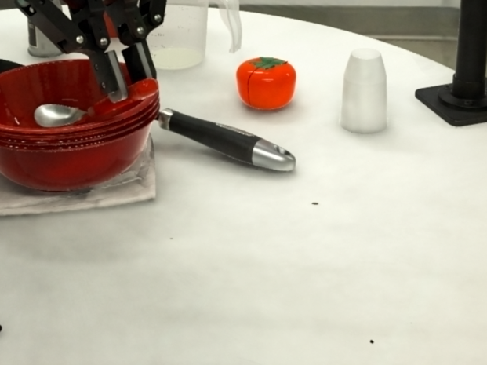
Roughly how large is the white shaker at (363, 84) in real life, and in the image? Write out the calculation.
True size ≈ 7.8 cm
Endpoints: (363, 47), (363, 134)
Size in pixels = 134 - 47 = 87 px
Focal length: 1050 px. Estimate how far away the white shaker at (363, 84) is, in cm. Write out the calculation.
Depth = focal length · true size / size in pixels = 1050 · 7.8 / 87 = 94.1 cm
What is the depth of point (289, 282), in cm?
74.7
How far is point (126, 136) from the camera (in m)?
0.83
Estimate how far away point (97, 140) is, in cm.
82.4
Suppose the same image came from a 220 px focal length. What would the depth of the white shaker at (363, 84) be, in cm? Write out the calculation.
Depth = focal length · true size / size in pixels = 220 · 7.8 / 87 = 19.7 cm
